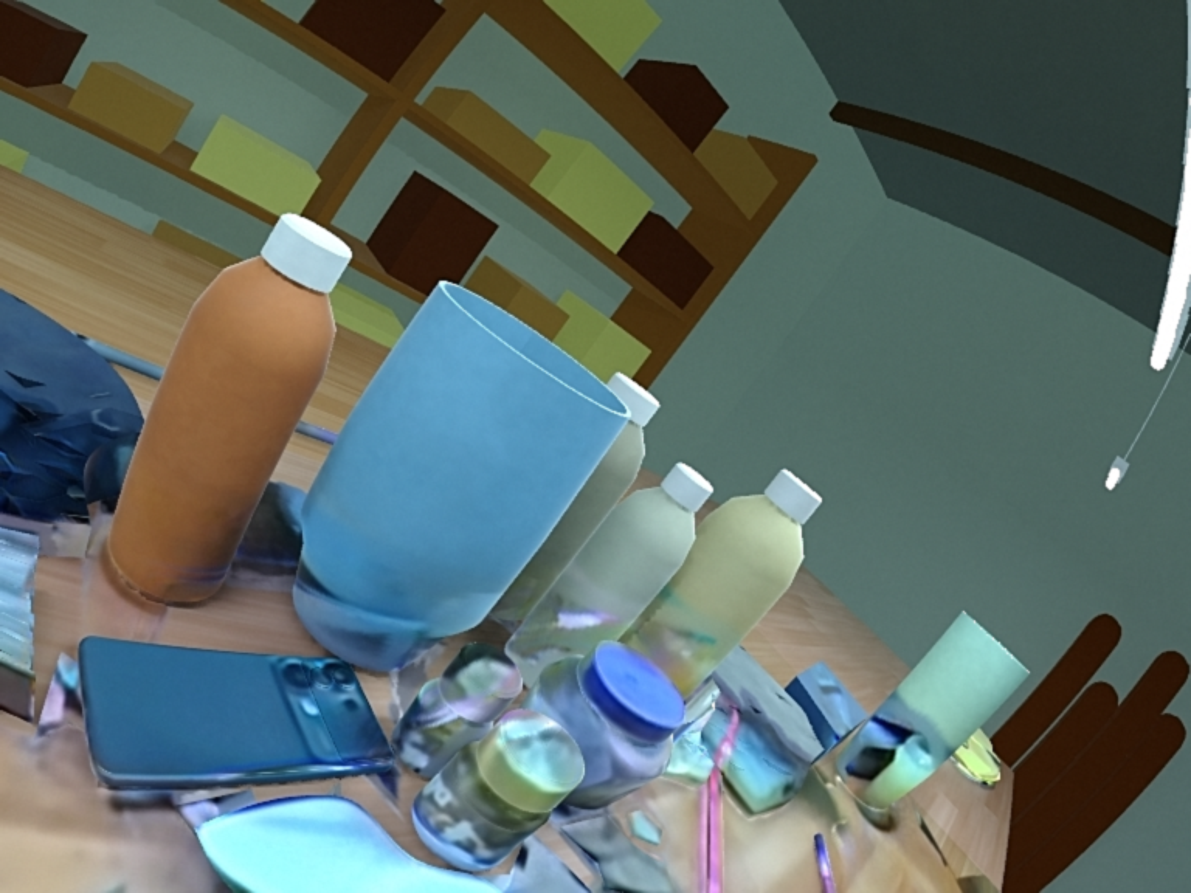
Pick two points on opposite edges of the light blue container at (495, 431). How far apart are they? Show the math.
Actual span ≈ 12.4 cm
Edge pixels: (341, 428), (530, 558)
Apparent span = √((530 − 341)² + (558 − 428)²) = 229 px
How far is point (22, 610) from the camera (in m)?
0.161
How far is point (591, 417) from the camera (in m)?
0.290
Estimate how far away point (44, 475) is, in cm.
21.7
